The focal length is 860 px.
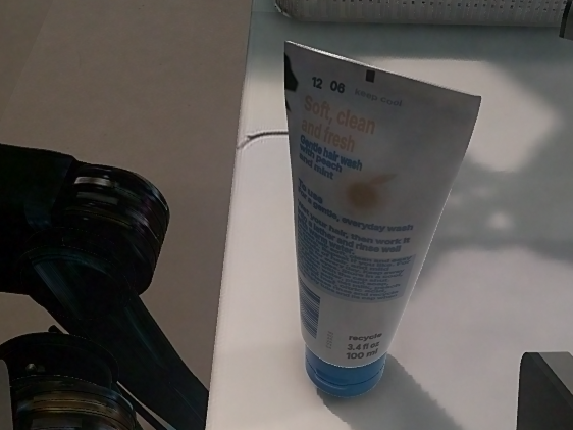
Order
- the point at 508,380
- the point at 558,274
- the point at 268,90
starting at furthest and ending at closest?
1. the point at 268,90
2. the point at 558,274
3. the point at 508,380

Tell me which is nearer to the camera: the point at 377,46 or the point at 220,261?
the point at 377,46

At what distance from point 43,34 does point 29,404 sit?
133.8cm

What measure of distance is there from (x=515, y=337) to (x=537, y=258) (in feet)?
0.15

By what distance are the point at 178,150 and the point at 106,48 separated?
1.140ft

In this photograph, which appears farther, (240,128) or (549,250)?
(240,128)

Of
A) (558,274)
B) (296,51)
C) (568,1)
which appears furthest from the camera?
(558,274)

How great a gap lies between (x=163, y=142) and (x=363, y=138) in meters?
1.34

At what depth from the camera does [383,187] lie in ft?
0.86

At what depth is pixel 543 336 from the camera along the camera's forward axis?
0.37 metres

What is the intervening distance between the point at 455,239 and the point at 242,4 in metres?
1.54

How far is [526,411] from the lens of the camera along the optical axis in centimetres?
14.1

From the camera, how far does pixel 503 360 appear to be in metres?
0.36

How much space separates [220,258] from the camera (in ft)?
4.53

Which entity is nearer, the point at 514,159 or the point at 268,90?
the point at 514,159

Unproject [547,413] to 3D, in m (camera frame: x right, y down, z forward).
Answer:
(0.039, 0.030, 0.130)

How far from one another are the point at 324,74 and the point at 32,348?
445 millimetres

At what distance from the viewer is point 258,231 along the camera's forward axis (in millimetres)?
409

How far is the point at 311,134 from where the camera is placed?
26.7 cm

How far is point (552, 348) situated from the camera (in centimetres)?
36.4

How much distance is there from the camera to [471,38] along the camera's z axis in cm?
51.3

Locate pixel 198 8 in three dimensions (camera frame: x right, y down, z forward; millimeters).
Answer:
(-189, -441, 1851)

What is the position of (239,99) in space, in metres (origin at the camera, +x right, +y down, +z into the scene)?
(-0.090, -0.220, 1.647)
